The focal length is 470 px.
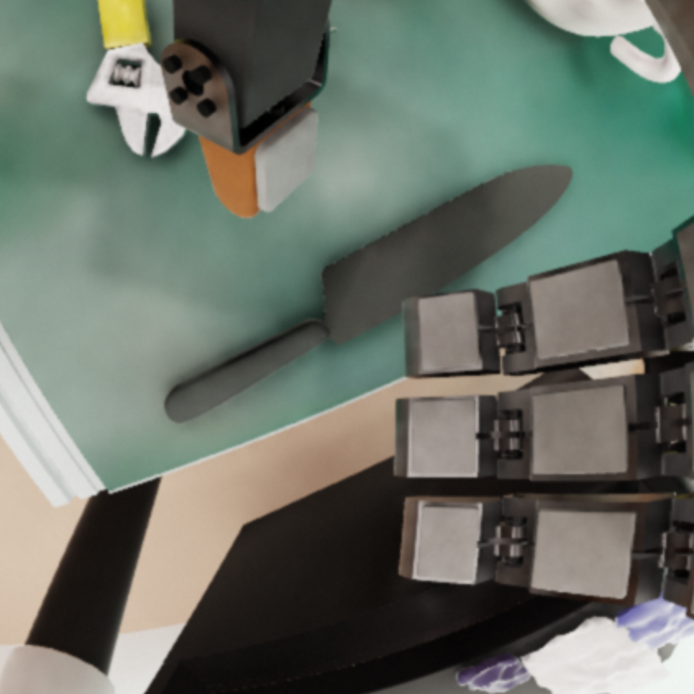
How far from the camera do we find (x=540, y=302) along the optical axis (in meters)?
0.146

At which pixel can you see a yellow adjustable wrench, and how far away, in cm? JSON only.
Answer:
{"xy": [122, 9], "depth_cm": 16.2}

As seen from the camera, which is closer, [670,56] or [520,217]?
[670,56]

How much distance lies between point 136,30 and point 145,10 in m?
0.014

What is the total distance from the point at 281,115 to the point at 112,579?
0.554 meters

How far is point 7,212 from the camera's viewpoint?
0.634 ft

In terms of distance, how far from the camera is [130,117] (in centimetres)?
18.3

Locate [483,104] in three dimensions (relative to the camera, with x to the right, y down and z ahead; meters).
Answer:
(0.078, -0.128, 0.221)

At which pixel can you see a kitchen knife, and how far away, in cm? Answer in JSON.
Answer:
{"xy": [474, 225], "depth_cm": 23.7}

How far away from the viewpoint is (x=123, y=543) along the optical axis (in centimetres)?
51.6

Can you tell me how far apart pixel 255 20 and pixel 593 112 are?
252mm

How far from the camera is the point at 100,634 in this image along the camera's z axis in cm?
38.6

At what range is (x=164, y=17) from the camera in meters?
0.176

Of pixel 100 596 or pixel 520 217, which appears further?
pixel 100 596

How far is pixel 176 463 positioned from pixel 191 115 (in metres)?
0.226

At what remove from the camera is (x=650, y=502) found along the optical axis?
4.41 inches

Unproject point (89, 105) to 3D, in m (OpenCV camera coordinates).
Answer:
(-0.125, -0.122, 0.184)

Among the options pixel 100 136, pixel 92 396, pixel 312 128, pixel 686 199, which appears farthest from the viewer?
pixel 686 199

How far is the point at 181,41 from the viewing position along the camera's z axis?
7.2 centimetres
